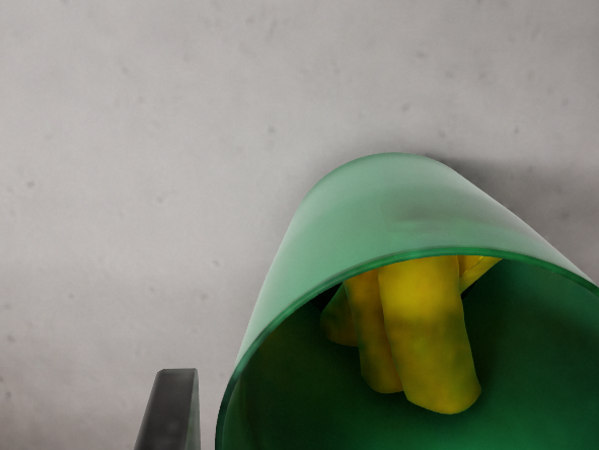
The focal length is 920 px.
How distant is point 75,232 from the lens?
23.0cm

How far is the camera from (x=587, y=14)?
21.2 centimetres

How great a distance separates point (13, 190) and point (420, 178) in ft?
0.33

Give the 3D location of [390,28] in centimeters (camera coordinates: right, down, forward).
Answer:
(2.1, -4.5, 21.2)

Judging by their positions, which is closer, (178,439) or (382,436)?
(178,439)

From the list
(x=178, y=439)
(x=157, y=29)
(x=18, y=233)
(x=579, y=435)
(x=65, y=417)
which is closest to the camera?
(x=178, y=439)

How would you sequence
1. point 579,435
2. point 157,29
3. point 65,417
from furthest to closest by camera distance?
point 65,417, point 157,29, point 579,435

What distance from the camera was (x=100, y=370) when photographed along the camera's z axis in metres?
0.25

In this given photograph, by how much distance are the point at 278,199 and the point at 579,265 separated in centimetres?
8.0

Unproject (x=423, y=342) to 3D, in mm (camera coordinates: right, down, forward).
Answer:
(26, 25, 199)

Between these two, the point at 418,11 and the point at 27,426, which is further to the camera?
the point at 27,426

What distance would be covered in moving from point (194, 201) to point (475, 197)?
7.6 centimetres

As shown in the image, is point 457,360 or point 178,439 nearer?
point 178,439

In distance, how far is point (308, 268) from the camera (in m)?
0.16

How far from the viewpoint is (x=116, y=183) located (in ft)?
0.74

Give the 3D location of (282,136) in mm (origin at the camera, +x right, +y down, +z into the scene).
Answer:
(-4, -21, 221)

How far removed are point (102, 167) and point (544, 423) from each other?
0.385 ft

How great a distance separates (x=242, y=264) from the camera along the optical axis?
0.24 metres

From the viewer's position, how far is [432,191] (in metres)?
0.18

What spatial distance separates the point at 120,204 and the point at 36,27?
0.05 m

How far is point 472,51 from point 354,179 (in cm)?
4.3

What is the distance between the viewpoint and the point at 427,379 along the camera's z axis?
205 millimetres

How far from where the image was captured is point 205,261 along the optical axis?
0.23 metres
